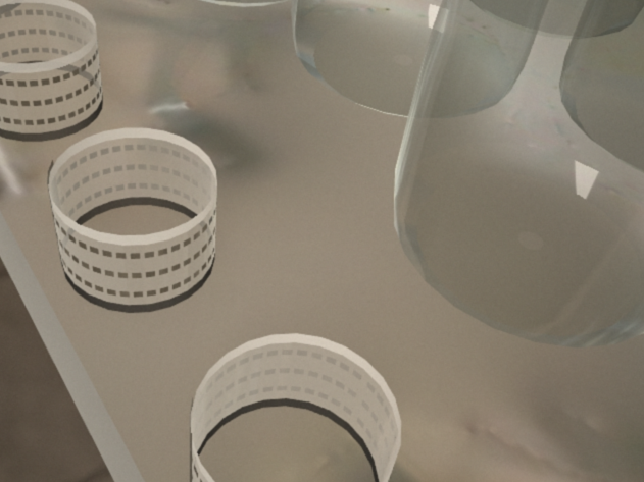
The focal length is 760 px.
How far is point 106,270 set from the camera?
0.472 ft

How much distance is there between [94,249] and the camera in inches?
5.54

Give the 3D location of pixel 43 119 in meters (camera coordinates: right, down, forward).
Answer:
(-0.067, -0.029, 0.182)

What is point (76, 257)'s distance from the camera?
0.477 ft

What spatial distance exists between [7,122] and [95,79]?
0.023 m

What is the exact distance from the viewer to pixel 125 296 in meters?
0.149

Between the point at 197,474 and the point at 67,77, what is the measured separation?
0.350 ft

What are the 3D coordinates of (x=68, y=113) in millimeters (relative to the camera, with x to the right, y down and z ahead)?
(-61, -31, 185)

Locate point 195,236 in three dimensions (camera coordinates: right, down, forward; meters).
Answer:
(-0.024, -0.001, 0.146)

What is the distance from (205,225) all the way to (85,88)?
61 mm

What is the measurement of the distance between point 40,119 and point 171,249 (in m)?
0.063

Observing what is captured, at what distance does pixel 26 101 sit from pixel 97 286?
2.22 inches

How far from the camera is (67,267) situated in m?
0.151

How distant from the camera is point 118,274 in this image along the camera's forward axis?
0.144m

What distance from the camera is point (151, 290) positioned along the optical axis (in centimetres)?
14.9

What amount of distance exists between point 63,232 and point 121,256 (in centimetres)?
1.3

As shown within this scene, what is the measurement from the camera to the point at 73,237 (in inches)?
5.57

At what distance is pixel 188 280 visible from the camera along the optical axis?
153 millimetres
